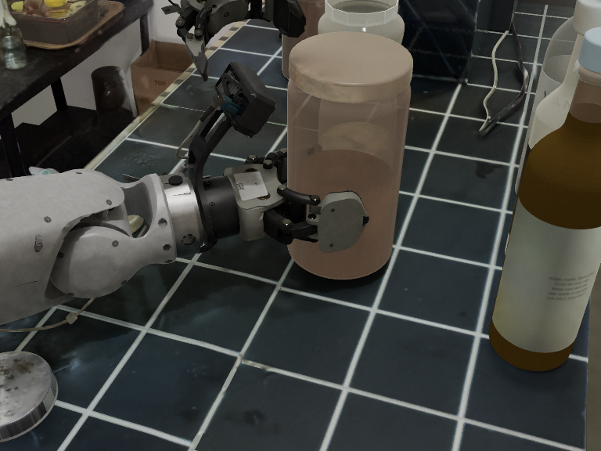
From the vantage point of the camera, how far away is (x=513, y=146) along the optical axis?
0.91m

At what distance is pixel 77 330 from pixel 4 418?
0.382 feet

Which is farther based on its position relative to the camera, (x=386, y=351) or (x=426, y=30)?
(x=426, y=30)

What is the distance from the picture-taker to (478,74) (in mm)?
1066

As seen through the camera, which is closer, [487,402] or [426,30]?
[487,402]

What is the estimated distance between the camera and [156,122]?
96.9 centimetres

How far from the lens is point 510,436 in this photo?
0.57 m

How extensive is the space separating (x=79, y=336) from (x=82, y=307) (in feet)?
0.13

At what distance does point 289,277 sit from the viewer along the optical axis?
719 millimetres

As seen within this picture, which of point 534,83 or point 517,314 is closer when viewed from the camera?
point 517,314

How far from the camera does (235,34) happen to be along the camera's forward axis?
3.932 ft

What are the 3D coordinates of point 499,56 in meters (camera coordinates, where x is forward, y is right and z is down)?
(1.113, 0.314, -0.266)

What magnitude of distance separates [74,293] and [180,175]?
0.443ft

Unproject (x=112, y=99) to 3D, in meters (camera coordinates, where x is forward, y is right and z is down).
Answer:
(2.453, -0.654, -0.439)

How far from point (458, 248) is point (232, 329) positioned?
0.26 m

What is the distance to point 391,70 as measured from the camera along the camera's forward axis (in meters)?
0.58

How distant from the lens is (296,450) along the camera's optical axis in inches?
22.06
